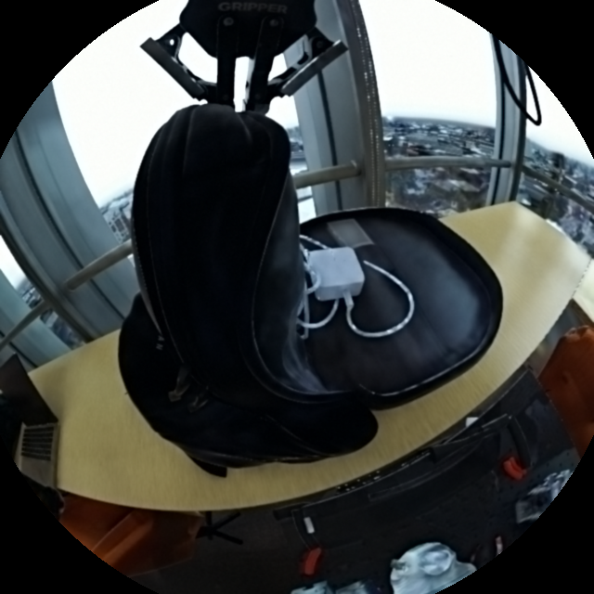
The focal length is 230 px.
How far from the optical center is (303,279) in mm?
121

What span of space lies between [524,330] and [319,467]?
17.23 inches

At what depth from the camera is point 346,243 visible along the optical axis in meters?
0.30

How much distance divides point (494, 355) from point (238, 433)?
0.40m

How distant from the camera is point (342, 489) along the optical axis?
609 millimetres

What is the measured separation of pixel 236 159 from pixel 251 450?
213mm

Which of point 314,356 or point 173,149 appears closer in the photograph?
point 173,149

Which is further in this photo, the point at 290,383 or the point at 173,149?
the point at 290,383

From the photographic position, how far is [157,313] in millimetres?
80

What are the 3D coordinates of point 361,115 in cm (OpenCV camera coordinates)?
(14.3, -40.1, 37.1)

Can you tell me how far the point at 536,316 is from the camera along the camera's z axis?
0.909 ft

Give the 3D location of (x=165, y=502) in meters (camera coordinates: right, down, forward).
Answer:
(-0.199, 0.312, 0.197)

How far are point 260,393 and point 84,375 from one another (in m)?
0.64

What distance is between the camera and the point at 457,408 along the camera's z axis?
235mm

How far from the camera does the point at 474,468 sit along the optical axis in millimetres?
162

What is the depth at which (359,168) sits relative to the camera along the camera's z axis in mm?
483

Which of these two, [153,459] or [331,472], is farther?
[153,459]
